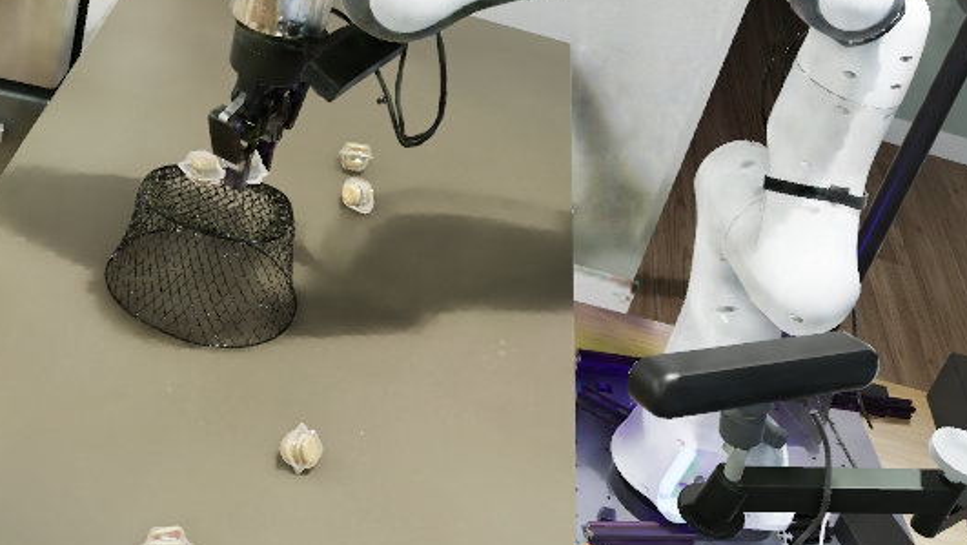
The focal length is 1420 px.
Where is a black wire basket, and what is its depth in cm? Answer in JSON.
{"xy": [246, 234], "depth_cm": 137.8}
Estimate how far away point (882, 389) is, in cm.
194.8
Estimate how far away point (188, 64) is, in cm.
182.7
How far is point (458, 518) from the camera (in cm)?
128.8
